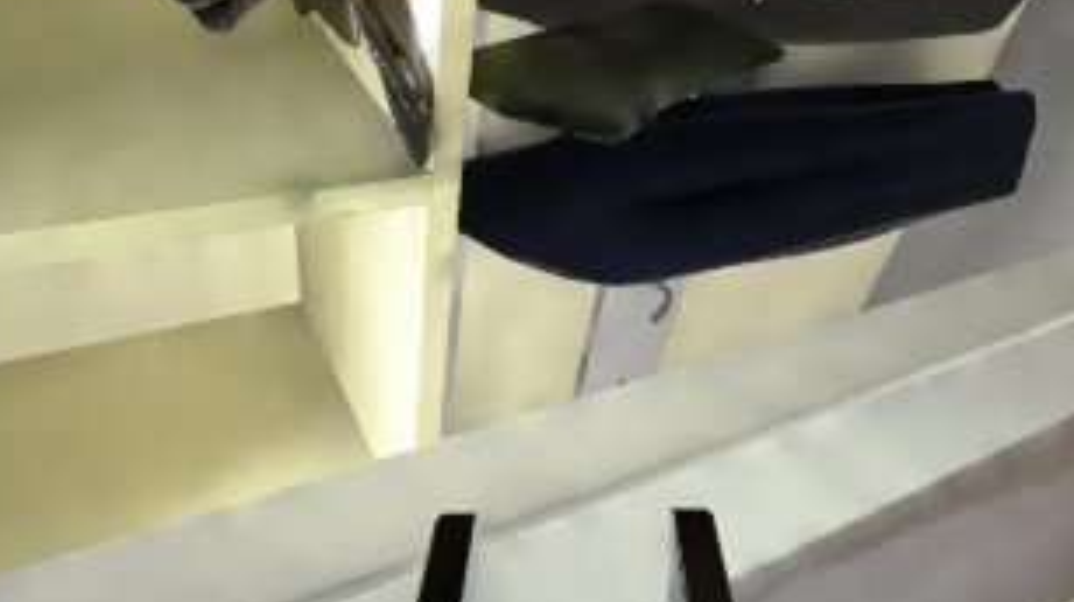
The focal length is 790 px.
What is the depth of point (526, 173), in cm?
72.3
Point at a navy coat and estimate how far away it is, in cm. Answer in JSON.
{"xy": [869, 159], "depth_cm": 86.2}
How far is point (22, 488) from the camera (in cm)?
60.3
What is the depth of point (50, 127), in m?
0.39
